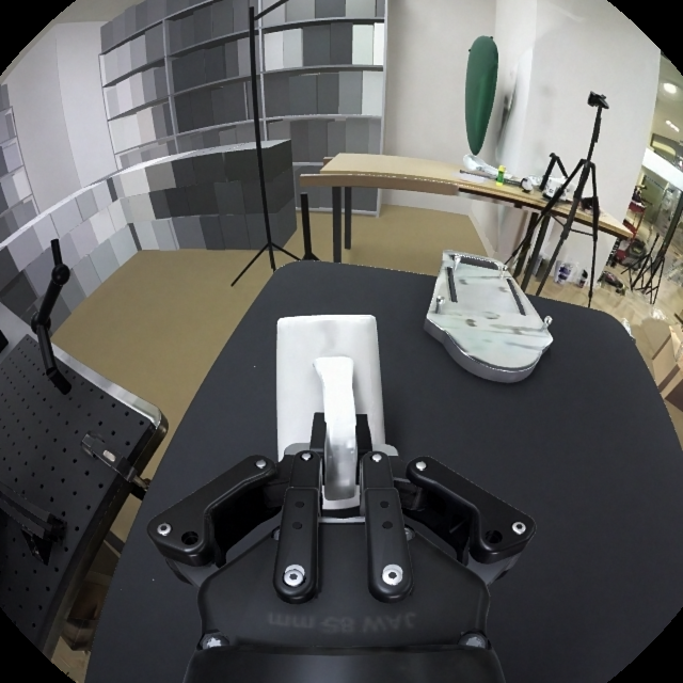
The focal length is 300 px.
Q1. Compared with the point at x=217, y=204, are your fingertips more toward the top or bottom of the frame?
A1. bottom

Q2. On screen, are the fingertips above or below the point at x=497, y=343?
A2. below

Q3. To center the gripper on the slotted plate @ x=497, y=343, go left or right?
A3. right

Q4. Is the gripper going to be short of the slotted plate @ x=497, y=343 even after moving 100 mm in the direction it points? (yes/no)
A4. yes

